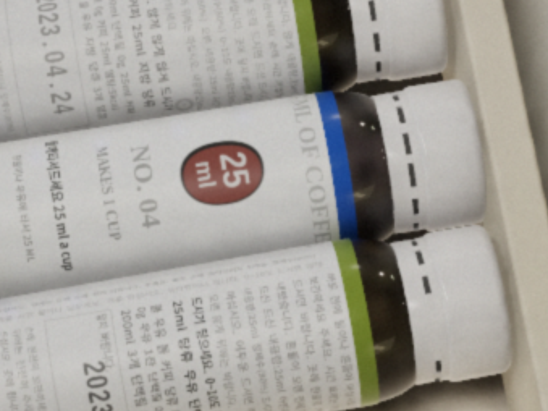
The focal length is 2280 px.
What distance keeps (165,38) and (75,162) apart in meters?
0.023

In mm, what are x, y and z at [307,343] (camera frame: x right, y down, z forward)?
(5, 19, 312)

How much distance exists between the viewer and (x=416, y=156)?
12.70 inches

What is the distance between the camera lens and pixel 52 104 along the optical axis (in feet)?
1.083

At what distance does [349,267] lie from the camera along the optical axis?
31.5cm

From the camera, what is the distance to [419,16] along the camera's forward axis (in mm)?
331

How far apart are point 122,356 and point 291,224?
0.031 meters

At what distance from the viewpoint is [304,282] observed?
1.031 feet

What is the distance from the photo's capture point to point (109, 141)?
32.4 centimetres

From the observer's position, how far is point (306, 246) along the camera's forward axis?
322 millimetres

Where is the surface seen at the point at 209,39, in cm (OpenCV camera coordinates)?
(-0.9, -2.4, 32.9)

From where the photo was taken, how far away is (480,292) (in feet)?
1.031

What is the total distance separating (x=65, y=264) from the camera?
32.1cm

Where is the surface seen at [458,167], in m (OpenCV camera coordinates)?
(0.026, -0.005, 0.323)
